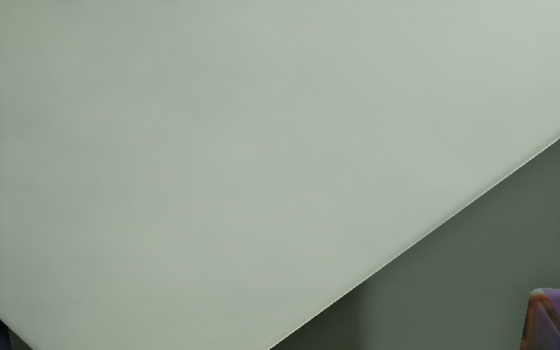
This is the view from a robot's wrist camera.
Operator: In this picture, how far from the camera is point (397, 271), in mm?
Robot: 122 mm
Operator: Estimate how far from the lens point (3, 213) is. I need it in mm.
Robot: 78 mm
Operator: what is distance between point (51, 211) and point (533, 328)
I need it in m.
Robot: 0.070 m
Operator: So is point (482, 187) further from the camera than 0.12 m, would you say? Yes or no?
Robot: No
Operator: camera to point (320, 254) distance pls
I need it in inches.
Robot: 3.3 in
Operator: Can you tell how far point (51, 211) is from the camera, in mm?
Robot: 79 mm
